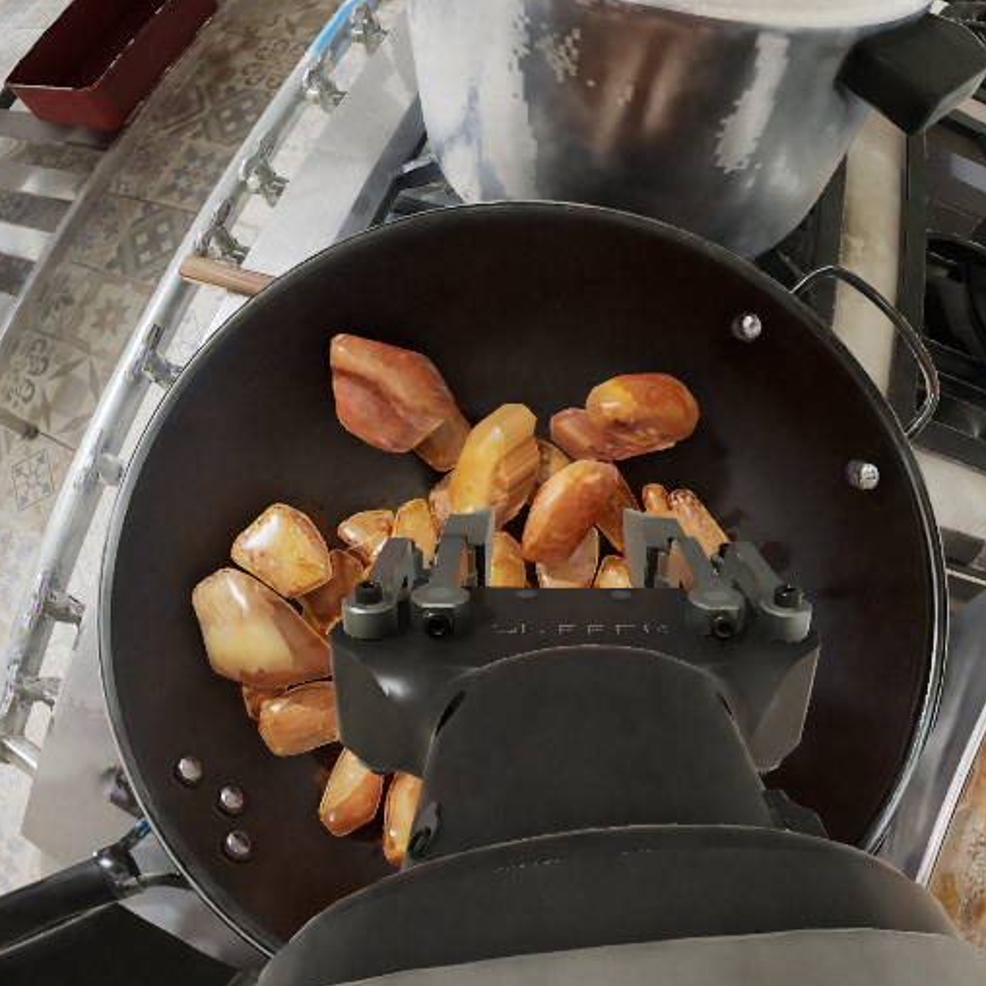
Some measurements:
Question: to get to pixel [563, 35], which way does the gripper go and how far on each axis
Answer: 0.1 in to the right, then 6.7 in up, then 0.2 in forward

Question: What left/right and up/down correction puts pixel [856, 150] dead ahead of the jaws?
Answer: 9.1 in to the right, then 7.8 in up

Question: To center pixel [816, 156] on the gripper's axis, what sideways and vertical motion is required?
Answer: 4.7 in to the right, then 5.7 in up

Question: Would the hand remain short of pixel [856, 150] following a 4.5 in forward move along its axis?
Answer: yes

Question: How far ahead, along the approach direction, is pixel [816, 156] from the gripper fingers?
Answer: 2.6 in

